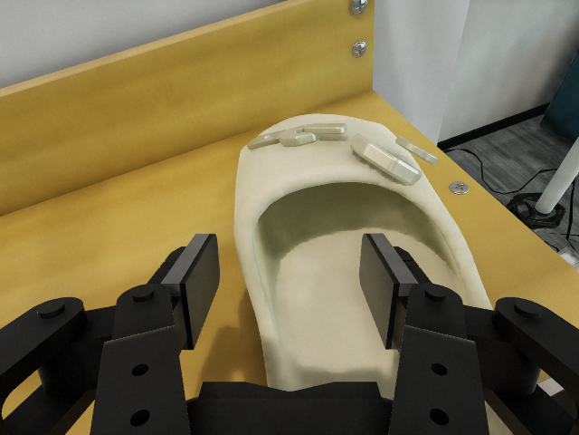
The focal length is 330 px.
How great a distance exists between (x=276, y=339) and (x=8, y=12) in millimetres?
265

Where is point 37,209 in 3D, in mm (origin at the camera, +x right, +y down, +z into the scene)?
(-194, -6, 253)

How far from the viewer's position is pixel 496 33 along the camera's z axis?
1.11 meters

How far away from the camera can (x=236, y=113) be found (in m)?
0.26

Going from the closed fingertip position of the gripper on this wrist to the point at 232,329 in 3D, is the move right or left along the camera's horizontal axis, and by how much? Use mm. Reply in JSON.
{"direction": "left", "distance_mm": 28}

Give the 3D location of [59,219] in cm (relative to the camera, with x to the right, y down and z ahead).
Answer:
(-16.9, 0.2, 24.2)

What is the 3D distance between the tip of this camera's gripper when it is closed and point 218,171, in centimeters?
14.4

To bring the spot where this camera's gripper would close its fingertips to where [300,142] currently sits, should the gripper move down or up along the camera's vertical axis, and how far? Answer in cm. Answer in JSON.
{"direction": "up", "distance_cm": 4.7}

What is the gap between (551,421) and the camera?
0.231ft

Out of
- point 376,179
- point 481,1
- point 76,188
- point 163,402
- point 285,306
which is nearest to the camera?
point 163,402

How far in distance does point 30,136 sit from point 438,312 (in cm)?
26.8

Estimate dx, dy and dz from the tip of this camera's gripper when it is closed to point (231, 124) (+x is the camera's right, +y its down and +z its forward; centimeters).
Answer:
(-4.7, -9.1, 14.3)

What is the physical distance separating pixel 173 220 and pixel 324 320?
0.441 ft

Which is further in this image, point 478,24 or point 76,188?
point 478,24

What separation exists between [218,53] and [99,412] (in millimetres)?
230

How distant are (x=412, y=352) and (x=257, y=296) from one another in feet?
0.24

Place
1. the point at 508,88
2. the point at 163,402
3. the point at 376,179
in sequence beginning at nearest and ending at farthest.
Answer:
the point at 163,402 → the point at 376,179 → the point at 508,88

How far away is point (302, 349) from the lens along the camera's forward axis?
0.410 feet

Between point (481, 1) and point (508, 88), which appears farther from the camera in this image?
point (508, 88)

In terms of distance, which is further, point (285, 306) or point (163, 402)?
point (285, 306)

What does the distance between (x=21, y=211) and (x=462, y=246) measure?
0.30 metres

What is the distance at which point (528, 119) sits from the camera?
1469mm

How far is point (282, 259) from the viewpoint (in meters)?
0.15

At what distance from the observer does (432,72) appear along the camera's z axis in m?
0.35

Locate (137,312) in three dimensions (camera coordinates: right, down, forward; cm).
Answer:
(-3.4, 2.1, 7.4)

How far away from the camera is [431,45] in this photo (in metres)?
0.33

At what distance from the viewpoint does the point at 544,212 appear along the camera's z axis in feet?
3.71
